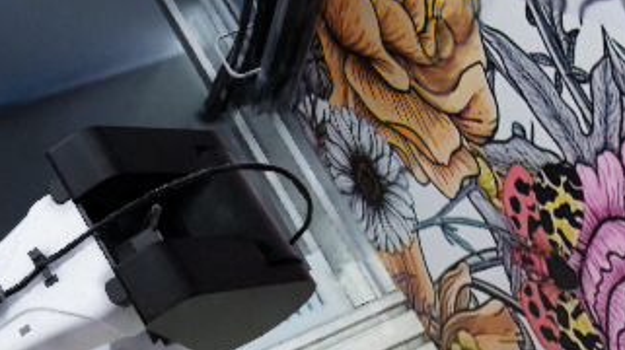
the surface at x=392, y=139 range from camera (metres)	0.94
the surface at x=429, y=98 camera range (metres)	0.87
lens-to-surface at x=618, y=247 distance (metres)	0.74
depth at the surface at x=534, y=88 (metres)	0.76
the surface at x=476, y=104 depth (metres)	0.82
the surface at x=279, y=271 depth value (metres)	0.56
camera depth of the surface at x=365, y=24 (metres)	0.91
